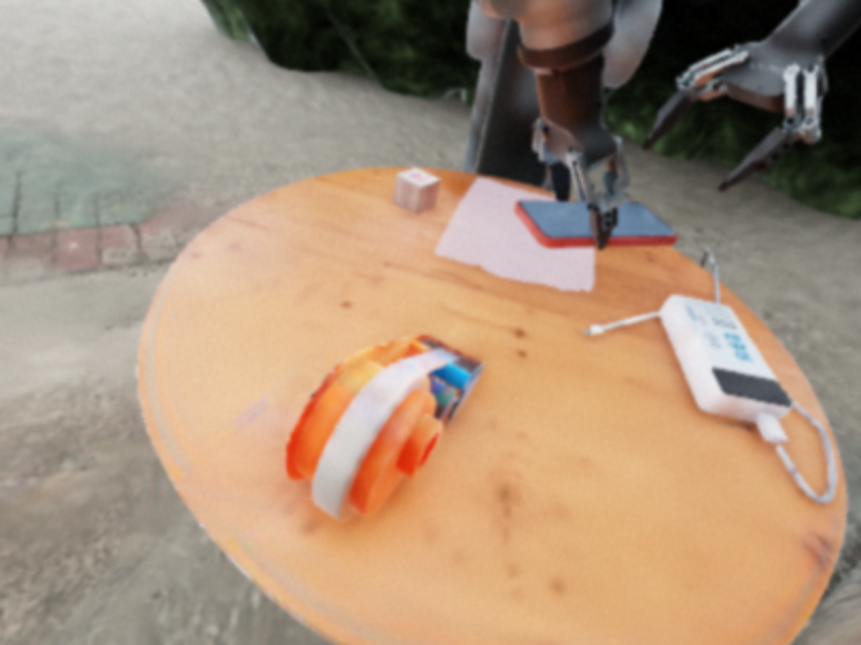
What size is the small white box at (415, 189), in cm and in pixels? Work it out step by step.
Real size ~ 5.9 cm
Opposite edges: (412, 211), (419, 169)
Size in pixels = sqrt((419 - 412)**2 + (211 - 169)**2) = 43 px
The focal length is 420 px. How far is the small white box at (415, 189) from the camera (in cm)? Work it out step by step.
Depth = focal length * real size / size in pixels = 420 * 5.9 / 43 = 57.6 cm
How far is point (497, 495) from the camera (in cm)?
29.6
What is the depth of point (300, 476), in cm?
25.6
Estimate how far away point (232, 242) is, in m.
0.469
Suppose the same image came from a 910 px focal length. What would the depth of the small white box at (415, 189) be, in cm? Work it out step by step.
Depth = focal length * real size / size in pixels = 910 * 5.9 / 43 = 124.9 cm
